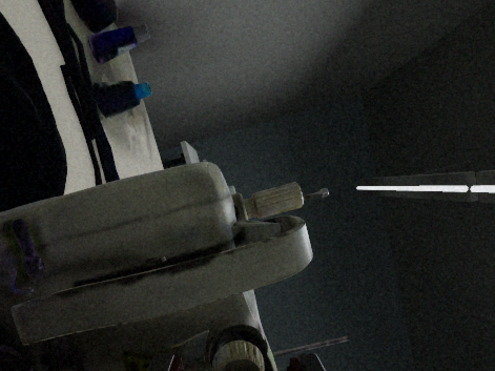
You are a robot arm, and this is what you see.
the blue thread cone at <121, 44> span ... 5.2 inches.
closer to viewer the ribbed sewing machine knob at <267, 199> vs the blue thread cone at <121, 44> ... The ribbed sewing machine knob.
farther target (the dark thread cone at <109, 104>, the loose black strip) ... The dark thread cone.
